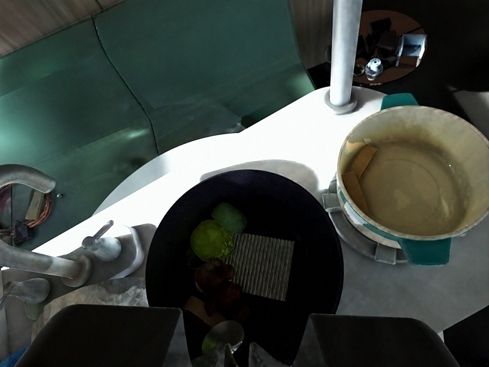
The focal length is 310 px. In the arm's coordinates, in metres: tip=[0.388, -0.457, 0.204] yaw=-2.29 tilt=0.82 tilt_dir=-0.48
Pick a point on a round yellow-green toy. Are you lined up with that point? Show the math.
Round yellow-green toy: at (204, 239)
Going straight down, the gripper lands at: (276, 332)
Gap right in the picture: about -0.066 m
Gap up in the picture: about 0.080 m
Picture right, in the arm's axes = (cos(yaw), sin(yaw)) = (cos(-2.29), sin(-2.29)) = (-0.659, -0.752)
Picture up, in the arm's axes = (-sin(yaw), cos(yaw)) = (0.752, -0.659)
Move = gap right * picture right + gap up * picture up = -0.066 * (-0.659, -0.752) + 0.080 * (0.752, -0.659) = (0.104, -0.003) m
New position = tip + move = (0.388, -0.457) + (0.104, -0.003) = (0.492, -0.460) m
Distance to move = sqrt(0.104^2 + (-0.003)^2) = 0.104 m
Lined up (within 0.02 m)? 0.104 >= 0.02, so no
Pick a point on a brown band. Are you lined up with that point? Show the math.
Brown band: at (190, 307)
Going straight down, the gripper lands at: (276, 332)
Gap right in the picture: about -0.074 m
Gap up in the picture: about 0.018 m
Picture right, in the arm's axes = (cos(yaw), sin(yaw)) = (cos(-2.29), sin(-2.29)) = (-0.659, -0.752)
Picture up, in the arm's axes = (-sin(yaw), cos(yaw)) = (0.752, -0.659)
Move = gap right * picture right + gap up * picture up = -0.074 * (-0.659, -0.752) + 0.018 * (0.752, -0.659) = (0.062, 0.044) m
New position = tip + move = (0.388, -0.457) + (0.062, 0.044) = (0.450, -0.413) m
Distance to move = sqrt(0.062^2 + 0.044^2) = 0.076 m
Lined up (within 0.02 m)? 0.076 >= 0.02, so no
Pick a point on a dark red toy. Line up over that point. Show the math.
Dark red toy: at (210, 283)
Going straight down, the gripper lands at: (276, 332)
Gap right in the picture: about -0.056 m
Gap up in the picture: about 0.039 m
Picture right, in the arm's axes = (cos(yaw), sin(yaw)) = (cos(-2.29), sin(-2.29)) = (-0.659, -0.752)
Picture up, in the arm's axes = (-sin(yaw), cos(yaw)) = (0.752, -0.659)
Move = gap right * picture right + gap up * picture up = -0.056 * (-0.659, -0.752) + 0.039 * (0.752, -0.659) = (0.066, 0.016) m
New position = tip + move = (0.388, -0.457) + (0.066, 0.016) = (0.454, -0.441) m
Distance to move = sqrt(0.066^2 + 0.016^2) = 0.068 m
Lined up before moving (within 0.02 m)? 0.068 >= 0.02, so no
